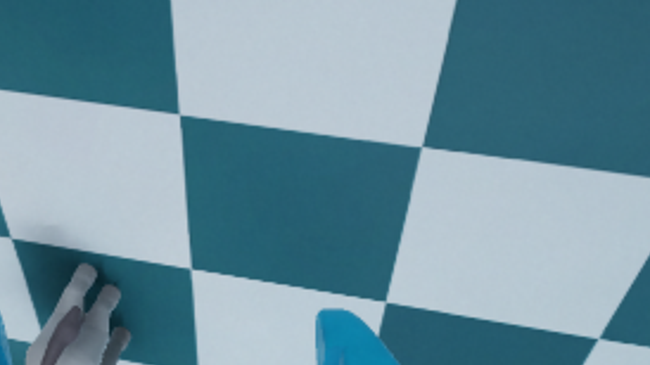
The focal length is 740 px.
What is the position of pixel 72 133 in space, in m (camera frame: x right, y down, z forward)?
(-0.065, -0.013, 0.184)

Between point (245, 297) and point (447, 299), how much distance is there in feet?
0.191

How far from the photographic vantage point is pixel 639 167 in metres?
0.170

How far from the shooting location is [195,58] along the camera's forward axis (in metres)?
0.164

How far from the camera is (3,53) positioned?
16.9 centimetres

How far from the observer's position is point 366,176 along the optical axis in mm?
181

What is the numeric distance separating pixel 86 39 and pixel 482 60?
3.38 inches

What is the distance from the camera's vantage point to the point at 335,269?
0.674 feet

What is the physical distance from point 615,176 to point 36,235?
15.6 centimetres

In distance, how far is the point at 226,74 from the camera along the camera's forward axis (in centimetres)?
16.6

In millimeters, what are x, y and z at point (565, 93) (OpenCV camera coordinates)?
(48, -18, 159)

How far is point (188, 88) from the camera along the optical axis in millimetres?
170

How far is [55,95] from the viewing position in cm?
17.6

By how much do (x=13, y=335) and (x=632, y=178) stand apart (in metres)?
0.205

